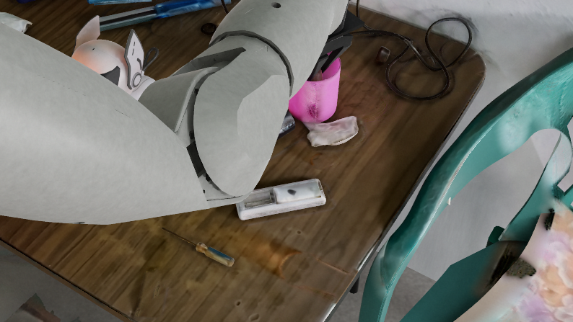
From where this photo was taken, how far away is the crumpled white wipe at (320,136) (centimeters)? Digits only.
112.0
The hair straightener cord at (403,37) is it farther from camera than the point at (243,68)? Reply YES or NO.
YES
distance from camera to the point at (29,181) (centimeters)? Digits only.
43.3
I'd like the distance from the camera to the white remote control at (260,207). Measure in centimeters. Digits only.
103.8
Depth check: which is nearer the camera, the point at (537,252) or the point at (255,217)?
point at (255,217)
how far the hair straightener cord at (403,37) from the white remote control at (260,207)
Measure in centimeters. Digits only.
41.7
